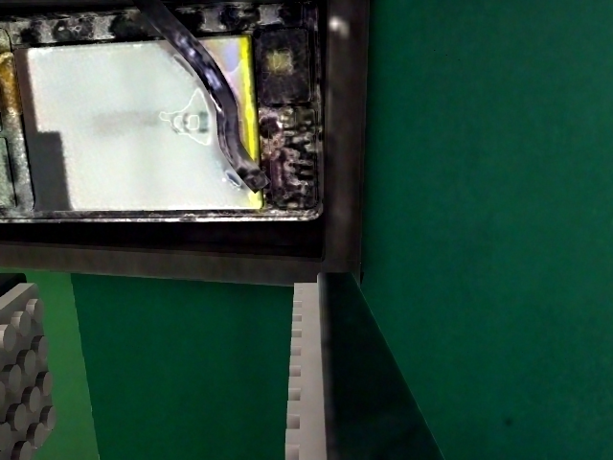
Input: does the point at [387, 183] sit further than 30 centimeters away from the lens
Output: nope
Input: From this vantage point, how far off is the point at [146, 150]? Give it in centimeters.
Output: 21.8 centimeters
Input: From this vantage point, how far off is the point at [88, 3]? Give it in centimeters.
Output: 20.7 centimeters
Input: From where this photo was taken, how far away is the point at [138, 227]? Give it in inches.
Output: 9.2 inches
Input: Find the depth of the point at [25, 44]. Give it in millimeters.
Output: 219 millimeters
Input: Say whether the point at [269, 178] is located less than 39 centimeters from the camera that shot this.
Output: yep
